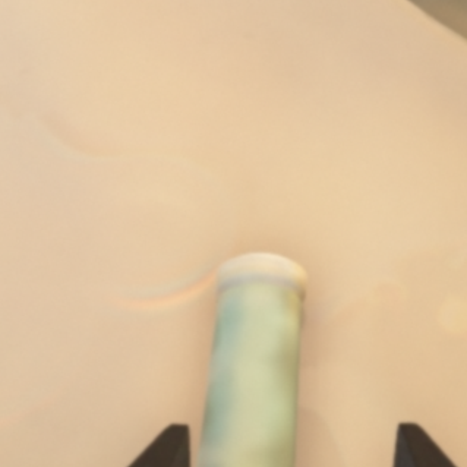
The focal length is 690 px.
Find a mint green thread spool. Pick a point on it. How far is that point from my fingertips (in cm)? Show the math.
Where the fingertips would meet: at (291, 456), depth: about 10.5 cm
Mint green thread spool: at (262, 390), depth: about 11.5 cm
Ahead = object depth - fingertip depth = 11.5 - 10.5 = 1.0 cm
Right of the fingertips: about -0.5 cm
Down from the fingertips: about -0.7 cm
Straight-line distance = sqrt(ahead^2 + right^2 + down^2) = sqrt(1.0^2 + (-0.5)^2 + (-0.7)^2) = 1.3 cm
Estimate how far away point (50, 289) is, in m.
0.14
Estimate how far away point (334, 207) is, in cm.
16.0
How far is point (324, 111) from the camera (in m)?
0.18
